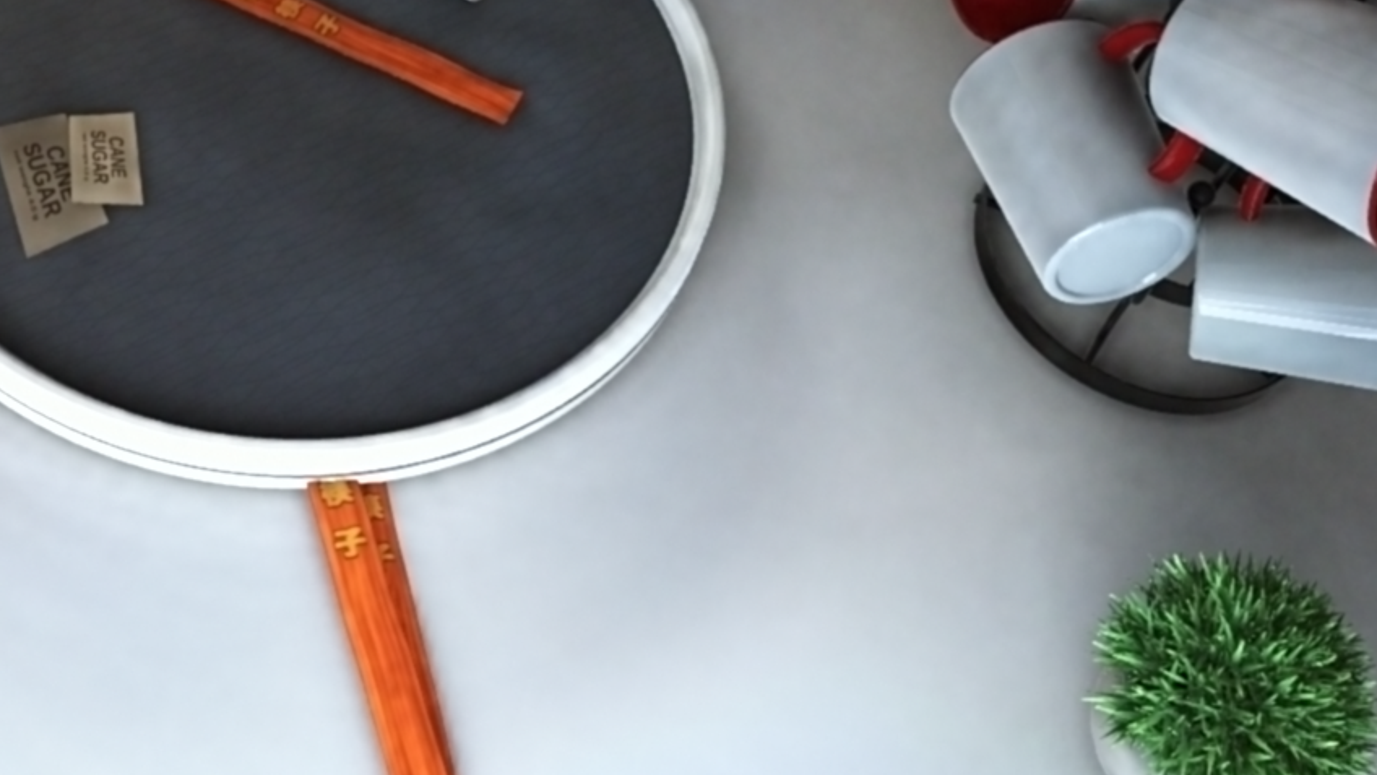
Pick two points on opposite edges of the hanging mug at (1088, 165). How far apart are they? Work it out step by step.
True size ~ 13.5 cm
Edge pixels: (1045, 22), (1128, 295)
Size in the image = sqrt((1128 - 1045)**2 + (295 - 22)**2) = 285 px
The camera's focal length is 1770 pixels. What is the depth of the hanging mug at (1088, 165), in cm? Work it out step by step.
Distance = focal length * true size / size in the image = 1770 * 13.5 / 285 = 83.8 cm
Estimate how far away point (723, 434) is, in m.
0.88
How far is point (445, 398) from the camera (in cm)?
83.8
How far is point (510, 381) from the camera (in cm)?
85.0
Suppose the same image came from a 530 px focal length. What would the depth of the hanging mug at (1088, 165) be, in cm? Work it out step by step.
Distance = focal length * true size / size in the image = 530 * 13.5 / 285 = 25.1 cm
